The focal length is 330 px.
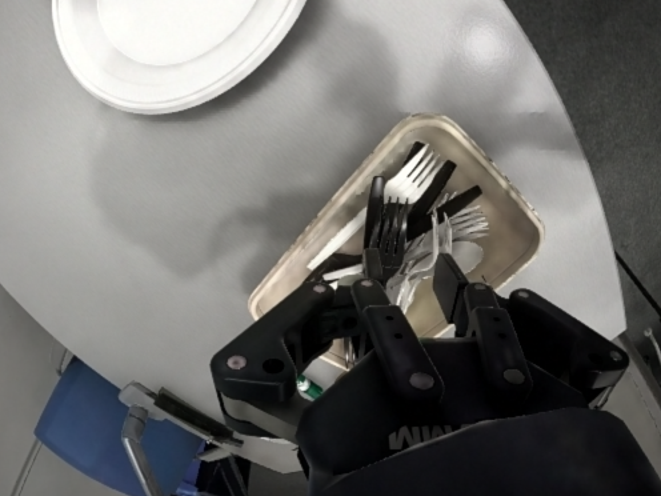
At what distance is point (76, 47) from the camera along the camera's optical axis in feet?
0.56

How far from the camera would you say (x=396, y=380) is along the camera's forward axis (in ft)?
0.24

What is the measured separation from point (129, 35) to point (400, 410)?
0.968 ft

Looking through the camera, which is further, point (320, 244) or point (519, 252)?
point (320, 244)

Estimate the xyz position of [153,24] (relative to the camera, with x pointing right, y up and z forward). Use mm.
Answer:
(-137, 168, 183)

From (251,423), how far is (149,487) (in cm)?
59.5

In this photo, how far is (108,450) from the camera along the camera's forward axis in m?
0.69

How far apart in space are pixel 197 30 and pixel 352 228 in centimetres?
20.0

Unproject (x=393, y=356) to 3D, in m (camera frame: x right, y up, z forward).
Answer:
(0.016, -0.028, 0.080)

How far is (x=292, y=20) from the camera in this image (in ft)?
0.54

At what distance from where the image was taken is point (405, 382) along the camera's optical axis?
0.07 metres

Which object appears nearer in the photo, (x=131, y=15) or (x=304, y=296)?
(x=304, y=296)

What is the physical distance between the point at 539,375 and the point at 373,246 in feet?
0.55

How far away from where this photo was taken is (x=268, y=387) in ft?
0.25

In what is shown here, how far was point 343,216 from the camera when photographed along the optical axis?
0.26 meters

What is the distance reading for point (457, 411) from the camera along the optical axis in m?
0.07
